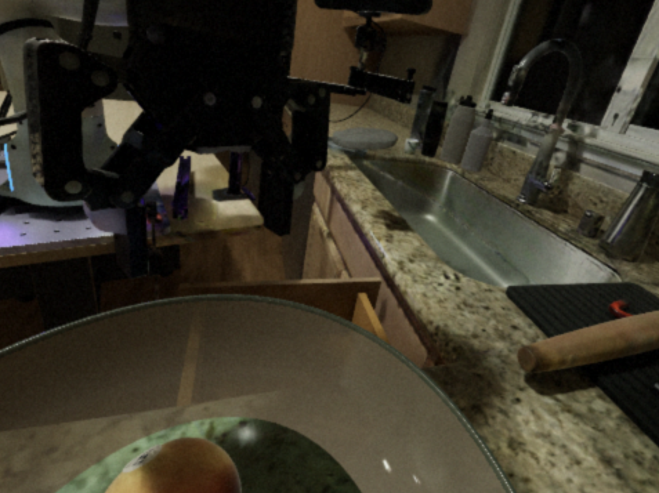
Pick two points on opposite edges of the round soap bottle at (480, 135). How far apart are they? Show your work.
Physical span ≈ 21.6 cm
Edges: (469, 171), (490, 109)
Span in pixels = sqrt((490 - 469)^2 + (171 - 109)^2) = 65 px
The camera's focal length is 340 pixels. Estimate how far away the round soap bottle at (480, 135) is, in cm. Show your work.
Depth = focal length * physical span / span in pixels = 340 * 21.6 / 65 = 113.0 cm
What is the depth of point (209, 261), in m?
1.94
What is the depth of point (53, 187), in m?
0.13
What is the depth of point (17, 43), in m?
0.46
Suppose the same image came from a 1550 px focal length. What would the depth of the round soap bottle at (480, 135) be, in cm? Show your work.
Depth = focal length * physical span / span in pixels = 1550 * 21.6 / 65 = 515.1 cm
